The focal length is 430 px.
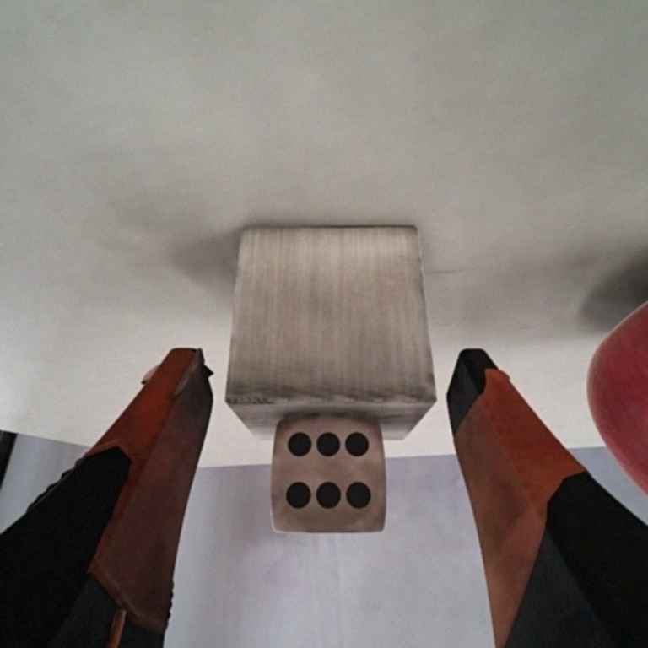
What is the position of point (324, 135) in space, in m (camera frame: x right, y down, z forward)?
(0.000, -0.039, 0.090)

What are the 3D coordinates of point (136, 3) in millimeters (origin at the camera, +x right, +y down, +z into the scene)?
(-29, -50, 67)

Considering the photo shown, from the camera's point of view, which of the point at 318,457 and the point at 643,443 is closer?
the point at 318,457

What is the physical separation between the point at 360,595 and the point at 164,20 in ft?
2.00

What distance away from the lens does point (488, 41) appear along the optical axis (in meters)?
0.07

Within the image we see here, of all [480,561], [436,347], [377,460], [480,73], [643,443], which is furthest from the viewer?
[480,561]

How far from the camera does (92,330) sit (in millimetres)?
181

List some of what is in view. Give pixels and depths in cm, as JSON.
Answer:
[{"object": "die", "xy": [330, 457], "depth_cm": 9.8}, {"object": "plain wooden cube", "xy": [294, 315], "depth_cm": 10.5}]

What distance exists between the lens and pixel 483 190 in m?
0.10

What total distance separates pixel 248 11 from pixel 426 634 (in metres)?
0.60

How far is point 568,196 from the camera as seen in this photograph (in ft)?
0.35

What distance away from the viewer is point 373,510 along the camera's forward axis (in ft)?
0.31

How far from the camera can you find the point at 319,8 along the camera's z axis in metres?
0.07

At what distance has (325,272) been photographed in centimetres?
11.1

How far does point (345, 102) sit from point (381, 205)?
0.03m

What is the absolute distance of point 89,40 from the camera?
7.2 centimetres

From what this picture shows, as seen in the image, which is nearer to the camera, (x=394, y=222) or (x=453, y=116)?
(x=453, y=116)

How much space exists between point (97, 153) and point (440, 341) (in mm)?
147
